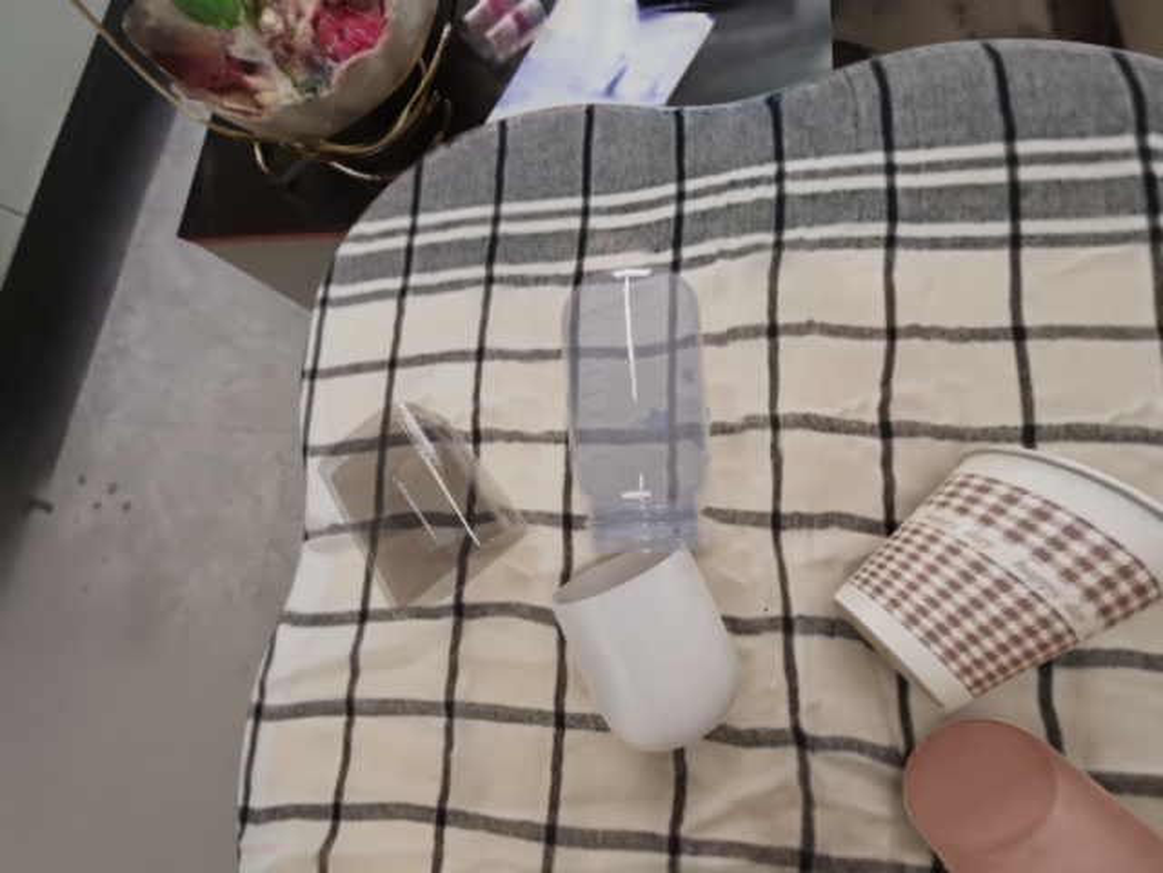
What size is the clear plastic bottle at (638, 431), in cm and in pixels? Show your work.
Actual span ≈ 12.1 cm
Edge pixels: (626, 265), (648, 552)
Apparent span = √((648 - 626)² + (552 - 265)²) = 288 px
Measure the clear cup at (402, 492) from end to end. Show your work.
Actual span ≈ 10.3 cm
Edge pixels: (354, 429), (469, 581)
Apparent span = √((469 - 354)² + (581 - 429)²) = 191 px
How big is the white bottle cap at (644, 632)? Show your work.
Actual span ≈ 8.6 cm
Edge pixels: (611, 558), (694, 741)
Apparent span = √((694 - 611)² + (741 - 558)²) = 201 px
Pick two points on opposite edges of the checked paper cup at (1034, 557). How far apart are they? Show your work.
Actual span ≈ 10.8 cm
Edge pixels: (915, 689), (1108, 476)
Apparent span = √((1108 - 915)² + (689 - 476)²) = 287 px
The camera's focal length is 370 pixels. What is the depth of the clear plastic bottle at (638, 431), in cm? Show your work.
Depth = focal length · actual span / apparent span = 370 · 12.1 / 288 = 15.5 cm
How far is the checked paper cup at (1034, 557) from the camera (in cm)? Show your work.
Depth = focal length · actual span / apparent span = 370 · 10.8 / 287 = 13.9 cm
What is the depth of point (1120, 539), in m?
0.123
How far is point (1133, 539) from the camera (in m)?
0.122
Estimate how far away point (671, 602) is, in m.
0.142
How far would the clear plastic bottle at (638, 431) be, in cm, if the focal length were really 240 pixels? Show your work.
Depth = focal length · actual span / apparent span = 240 · 12.1 / 288 = 10.1 cm
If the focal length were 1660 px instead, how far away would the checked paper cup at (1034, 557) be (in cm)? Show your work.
Depth = focal length · actual span / apparent span = 1660 · 10.8 / 287 = 62.5 cm
